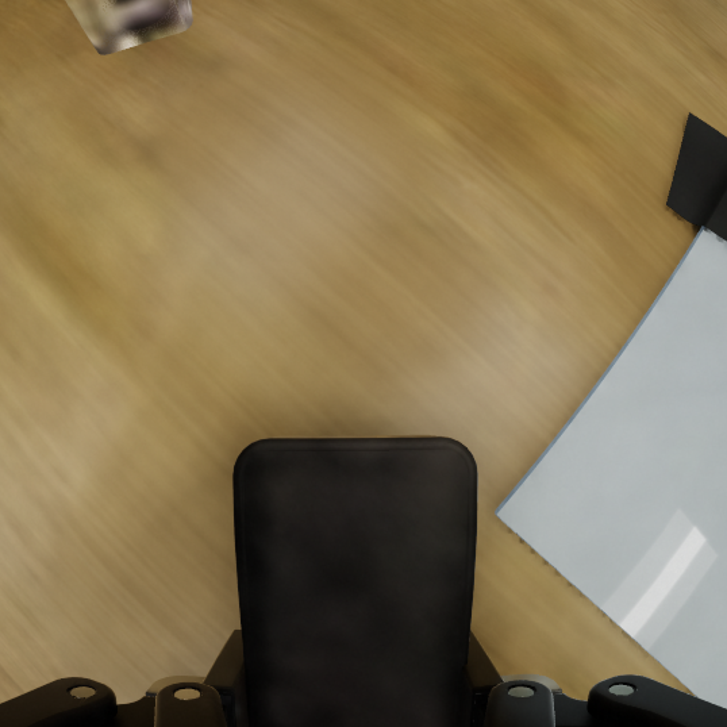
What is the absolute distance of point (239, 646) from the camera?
0.362ft

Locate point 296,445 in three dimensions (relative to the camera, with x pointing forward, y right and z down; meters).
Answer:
(0.108, -0.014, 0.017)

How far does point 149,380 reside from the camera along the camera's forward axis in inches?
5.79

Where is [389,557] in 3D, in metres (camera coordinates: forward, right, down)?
(0.105, 0.006, 0.040)

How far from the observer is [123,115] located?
0.159 m

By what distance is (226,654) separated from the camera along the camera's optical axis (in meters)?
0.105

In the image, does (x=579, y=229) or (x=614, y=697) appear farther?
(x=579, y=229)

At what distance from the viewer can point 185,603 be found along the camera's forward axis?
138 mm

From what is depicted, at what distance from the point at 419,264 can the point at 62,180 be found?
122 mm

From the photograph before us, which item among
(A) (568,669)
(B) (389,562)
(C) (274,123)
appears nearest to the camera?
(B) (389,562)

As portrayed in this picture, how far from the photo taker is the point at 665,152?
16.3 centimetres

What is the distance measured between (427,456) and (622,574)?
0.083m

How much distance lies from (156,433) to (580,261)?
5.38 inches

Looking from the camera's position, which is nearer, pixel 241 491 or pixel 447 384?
pixel 241 491

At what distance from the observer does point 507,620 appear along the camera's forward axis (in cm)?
14.0

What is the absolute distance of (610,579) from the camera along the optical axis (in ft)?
0.456

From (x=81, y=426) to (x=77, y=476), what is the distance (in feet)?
0.050
